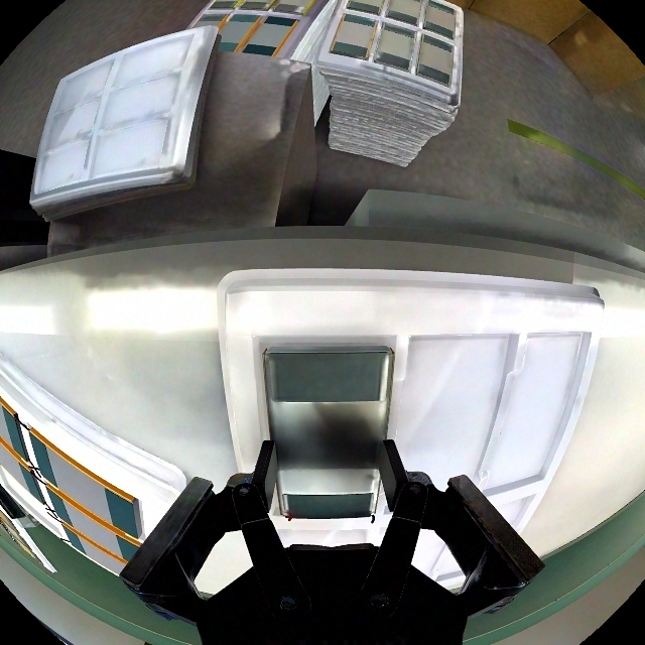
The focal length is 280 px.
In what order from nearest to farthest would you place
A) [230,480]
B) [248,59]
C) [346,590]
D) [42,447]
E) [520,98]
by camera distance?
1. [346,590]
2. [230,480]
3. [42,447]
4. [248,59]
5. [520,98]

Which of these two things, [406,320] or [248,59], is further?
[248,59]

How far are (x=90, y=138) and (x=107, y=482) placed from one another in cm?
43.3

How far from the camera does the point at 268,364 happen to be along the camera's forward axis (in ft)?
0.439

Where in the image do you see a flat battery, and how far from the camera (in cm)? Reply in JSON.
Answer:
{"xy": [330, 404], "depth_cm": 13.9}

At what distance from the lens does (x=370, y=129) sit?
2.056 ft

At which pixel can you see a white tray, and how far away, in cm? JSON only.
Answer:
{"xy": [335, 63], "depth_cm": 33.6}

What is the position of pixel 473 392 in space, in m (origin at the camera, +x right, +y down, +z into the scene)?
(0.090, 0.042, 0.150)

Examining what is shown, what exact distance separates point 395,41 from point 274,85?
0.272 m

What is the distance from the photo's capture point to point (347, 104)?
0.494 metres

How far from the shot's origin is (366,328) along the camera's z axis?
13.3 centimetres

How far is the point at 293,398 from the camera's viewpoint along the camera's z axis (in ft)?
0.450

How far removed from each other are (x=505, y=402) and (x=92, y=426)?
29.7 cm

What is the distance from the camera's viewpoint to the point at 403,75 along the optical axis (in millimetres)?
339

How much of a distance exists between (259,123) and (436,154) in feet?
2.447

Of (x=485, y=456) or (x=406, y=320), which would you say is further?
(x=485, y=456)

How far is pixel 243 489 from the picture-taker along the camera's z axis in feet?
0.337

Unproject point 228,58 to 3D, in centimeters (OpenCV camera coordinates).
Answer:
(-13.7, -38.2, 26.9)

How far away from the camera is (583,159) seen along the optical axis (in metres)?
0.751
